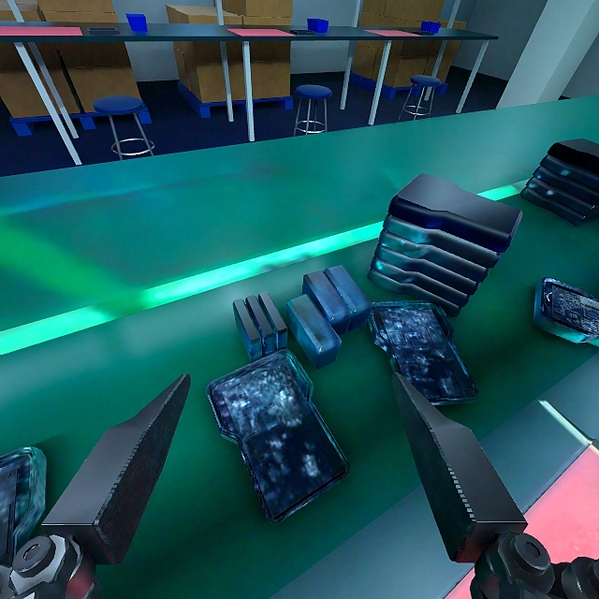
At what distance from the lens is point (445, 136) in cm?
94.5

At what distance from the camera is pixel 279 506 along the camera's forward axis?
0.805 ft

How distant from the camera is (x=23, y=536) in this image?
228 millimetres

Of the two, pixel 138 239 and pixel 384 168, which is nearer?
pixel 138 239

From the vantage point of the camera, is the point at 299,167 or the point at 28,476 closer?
the point at 28,476

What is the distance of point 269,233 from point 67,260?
0.33 metres

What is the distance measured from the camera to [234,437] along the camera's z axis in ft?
0.91

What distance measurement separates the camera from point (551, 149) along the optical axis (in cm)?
60.9

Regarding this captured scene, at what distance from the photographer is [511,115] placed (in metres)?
1.15

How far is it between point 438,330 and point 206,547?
33.7 centimetres

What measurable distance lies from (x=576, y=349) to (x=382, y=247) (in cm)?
29.9

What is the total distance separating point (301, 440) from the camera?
11.08 inches

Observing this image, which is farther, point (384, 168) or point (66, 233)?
point (384, 168)

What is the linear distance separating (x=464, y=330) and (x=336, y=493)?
0.28 metres

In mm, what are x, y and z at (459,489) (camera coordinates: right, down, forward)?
(41, 48, 74)

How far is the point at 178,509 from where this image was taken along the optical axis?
0.26 metres

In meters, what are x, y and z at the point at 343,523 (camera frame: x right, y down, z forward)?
(0.039, 0.199, 0.257)
